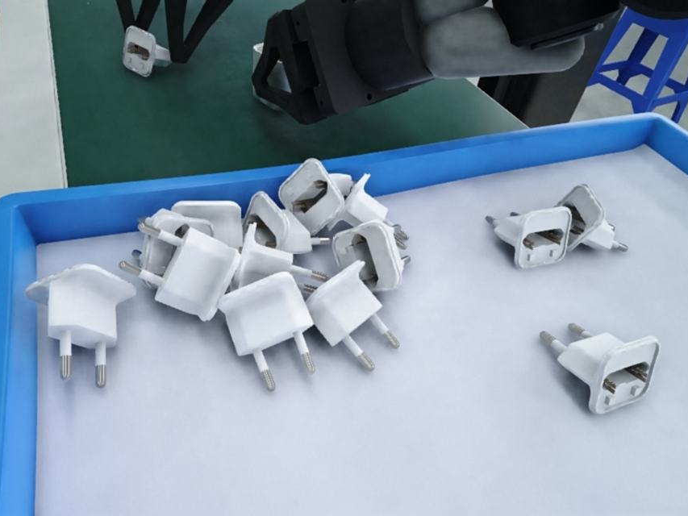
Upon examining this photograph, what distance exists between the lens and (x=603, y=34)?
64.9 centimetres

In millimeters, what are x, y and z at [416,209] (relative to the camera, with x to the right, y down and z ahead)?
(44, -30, 307)

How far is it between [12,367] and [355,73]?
0.23 m

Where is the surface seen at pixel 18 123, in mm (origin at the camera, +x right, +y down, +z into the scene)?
(-220, -91, 336)

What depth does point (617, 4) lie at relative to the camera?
0.25 metres

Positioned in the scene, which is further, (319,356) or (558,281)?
(558,281)

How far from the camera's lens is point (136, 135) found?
1.132ft

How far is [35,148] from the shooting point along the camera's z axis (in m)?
0.32

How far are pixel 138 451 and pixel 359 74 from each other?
0.775ft

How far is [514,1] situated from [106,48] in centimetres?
35.0

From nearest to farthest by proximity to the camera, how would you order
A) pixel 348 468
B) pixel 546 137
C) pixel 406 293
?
pixel 348 468, pixel 406 293, pixel 546 137

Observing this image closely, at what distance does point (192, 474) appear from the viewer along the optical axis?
179mm

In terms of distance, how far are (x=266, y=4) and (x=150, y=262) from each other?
45.3cm

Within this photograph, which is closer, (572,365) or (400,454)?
(400,454)

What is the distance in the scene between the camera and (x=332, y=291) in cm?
22.0

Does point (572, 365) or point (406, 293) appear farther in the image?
point (406, 293)

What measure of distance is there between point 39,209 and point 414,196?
0.21m

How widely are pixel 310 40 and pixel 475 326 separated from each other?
7.14 inches

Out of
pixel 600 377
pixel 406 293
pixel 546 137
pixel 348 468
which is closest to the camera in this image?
pixel 348 468

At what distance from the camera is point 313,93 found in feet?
1.05

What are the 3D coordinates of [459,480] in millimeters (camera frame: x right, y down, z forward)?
(44, 84, 191)

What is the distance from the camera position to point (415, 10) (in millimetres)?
267

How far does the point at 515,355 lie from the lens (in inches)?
9.39
